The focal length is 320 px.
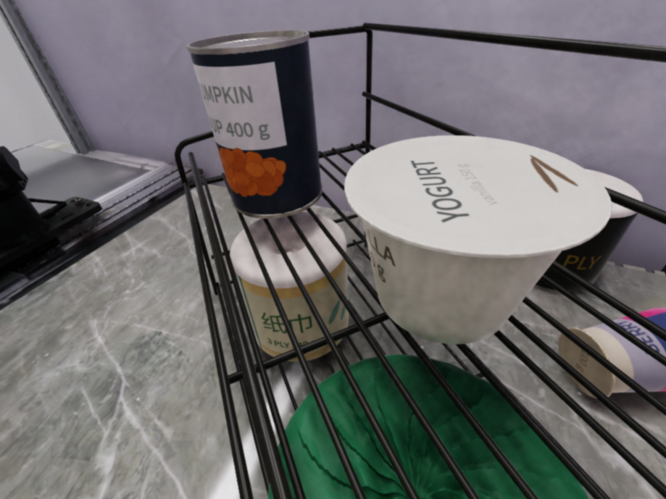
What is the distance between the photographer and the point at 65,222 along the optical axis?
0.459 metres

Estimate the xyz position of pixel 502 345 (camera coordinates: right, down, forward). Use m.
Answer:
(0.159, 0.090, 0.308)

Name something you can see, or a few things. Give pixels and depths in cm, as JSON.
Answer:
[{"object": "white vanilla yogurt cup", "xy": [465, 249], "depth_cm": 9.5}, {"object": "dark cylindrical container", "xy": [262, 85], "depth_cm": 18.2}, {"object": "black wire rack", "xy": [246, 374], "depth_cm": 11.3}]

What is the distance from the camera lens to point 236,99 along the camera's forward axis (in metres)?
0.186

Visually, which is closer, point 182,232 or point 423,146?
point 423,146

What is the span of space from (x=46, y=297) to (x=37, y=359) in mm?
101

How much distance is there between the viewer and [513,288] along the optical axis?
0.379 feet

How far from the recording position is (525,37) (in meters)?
0.163

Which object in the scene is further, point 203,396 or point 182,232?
point 182,232

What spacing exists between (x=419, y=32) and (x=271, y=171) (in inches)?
5.56

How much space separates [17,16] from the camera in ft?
1.938

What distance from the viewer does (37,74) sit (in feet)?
2.118

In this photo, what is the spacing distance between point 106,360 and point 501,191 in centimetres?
36.6

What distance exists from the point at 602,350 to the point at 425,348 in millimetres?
130

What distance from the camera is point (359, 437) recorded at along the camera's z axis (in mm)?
137

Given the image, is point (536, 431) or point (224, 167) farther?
point (224, 167)

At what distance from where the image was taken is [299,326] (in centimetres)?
25.0

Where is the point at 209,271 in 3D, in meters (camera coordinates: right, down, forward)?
(-0.136, 0.025, 0.354)
